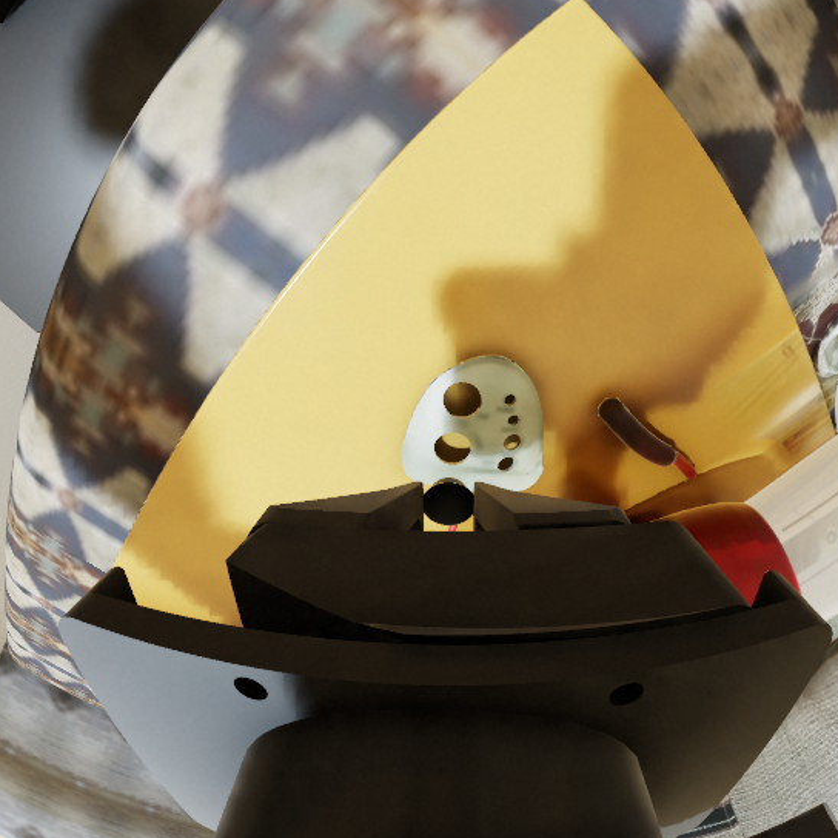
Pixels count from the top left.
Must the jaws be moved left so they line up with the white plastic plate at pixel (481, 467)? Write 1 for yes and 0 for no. 0
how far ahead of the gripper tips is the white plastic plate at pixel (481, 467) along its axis ~4.2 centimeters
